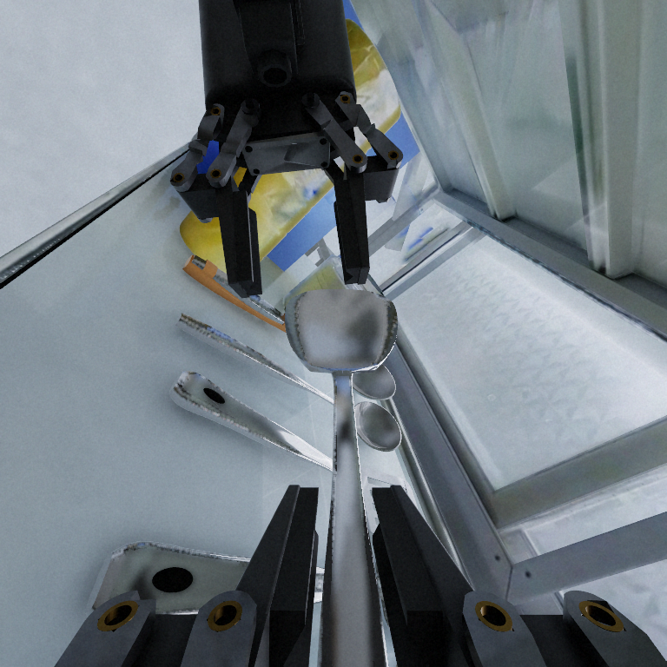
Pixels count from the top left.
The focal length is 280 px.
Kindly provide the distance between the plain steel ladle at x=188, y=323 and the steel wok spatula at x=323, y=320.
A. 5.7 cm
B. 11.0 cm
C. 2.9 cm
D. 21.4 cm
B. 11.0 cm
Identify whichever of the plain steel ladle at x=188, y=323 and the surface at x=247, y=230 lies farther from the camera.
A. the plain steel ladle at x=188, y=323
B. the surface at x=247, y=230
A. the plain steel ladle at x=188, y=323
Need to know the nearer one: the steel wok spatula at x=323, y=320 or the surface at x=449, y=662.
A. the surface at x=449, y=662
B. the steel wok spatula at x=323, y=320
A. the surface at x=449, y=662
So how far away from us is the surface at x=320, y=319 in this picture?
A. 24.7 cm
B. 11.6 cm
A. 24.7 cm
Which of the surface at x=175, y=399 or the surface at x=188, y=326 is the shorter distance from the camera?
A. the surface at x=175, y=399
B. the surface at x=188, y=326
A. the surface at x=175, y=399
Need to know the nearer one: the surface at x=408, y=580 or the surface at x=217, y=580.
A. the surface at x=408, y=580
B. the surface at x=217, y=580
A. the surface at x=408, y=580
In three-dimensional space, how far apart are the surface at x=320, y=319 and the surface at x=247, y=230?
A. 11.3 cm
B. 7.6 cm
A. 11.3 cm
